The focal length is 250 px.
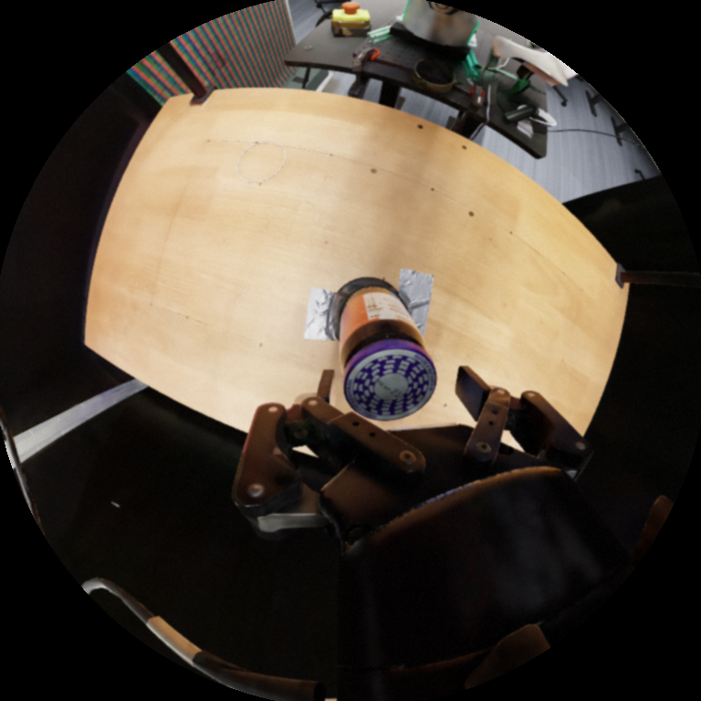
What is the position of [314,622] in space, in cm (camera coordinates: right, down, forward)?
(-5.8, 43.8, 22.0)

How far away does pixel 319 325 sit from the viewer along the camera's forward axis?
33.3cm

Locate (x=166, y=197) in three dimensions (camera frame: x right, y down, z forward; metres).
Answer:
(-0.318, -0.264, 0.284)

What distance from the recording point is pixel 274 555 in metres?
0.408

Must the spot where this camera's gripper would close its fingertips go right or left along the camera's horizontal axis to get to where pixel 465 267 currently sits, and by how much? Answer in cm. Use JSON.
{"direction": "right", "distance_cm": 13.9}

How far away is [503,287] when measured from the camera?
327 mm

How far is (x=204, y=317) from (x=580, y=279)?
683mm

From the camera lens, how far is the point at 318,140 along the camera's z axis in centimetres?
27.9

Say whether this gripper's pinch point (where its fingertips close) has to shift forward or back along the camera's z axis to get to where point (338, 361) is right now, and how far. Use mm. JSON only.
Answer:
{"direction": "forward", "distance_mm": 171}

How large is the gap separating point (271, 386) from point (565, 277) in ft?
1.807

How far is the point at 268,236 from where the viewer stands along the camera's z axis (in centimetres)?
30.8

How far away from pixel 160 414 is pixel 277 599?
63.8 centimetres

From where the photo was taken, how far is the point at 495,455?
6.9 cm

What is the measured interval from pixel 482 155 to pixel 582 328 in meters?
0.381

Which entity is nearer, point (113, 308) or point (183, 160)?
point (183, 160)

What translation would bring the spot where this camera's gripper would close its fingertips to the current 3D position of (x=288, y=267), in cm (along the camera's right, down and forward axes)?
(-11.5, -12.9, 14.5)

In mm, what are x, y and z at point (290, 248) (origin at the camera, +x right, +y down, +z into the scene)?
(-82, -140, 313)

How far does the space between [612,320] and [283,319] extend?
70.3 cm

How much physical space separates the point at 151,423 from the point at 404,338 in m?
0.771

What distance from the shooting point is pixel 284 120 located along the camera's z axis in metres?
0.267

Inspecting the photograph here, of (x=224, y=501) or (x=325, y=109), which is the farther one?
(x=224, y=501)

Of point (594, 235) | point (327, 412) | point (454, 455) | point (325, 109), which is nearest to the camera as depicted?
point (454, 455)

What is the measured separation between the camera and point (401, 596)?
0.084 feet

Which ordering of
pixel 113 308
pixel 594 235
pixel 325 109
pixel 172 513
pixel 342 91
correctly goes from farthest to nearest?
pixel 342 91 → pixel 594 235 → pixel 172 513 → pixel 113 308 → pixel 325 109

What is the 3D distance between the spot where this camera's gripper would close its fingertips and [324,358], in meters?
0.182

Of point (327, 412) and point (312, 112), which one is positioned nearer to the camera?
point (327, 412)

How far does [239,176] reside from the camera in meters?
0.284
